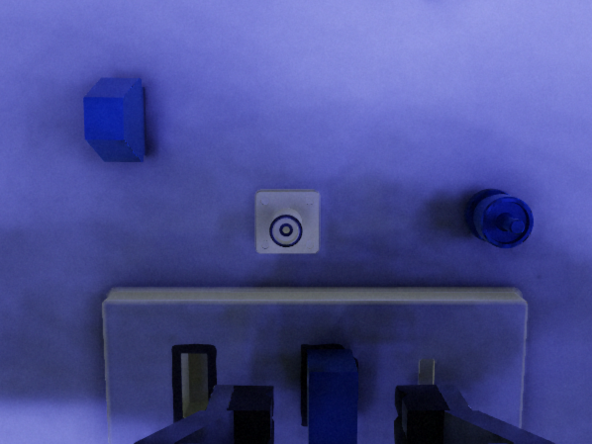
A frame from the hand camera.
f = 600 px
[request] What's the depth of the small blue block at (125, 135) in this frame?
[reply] About 5.6 inches.
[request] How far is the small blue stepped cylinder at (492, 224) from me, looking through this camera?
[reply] About 6.1 inches.
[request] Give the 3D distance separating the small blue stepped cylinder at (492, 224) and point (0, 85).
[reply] About 5.4 inches.
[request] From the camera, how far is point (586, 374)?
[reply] About 6.9 inches.
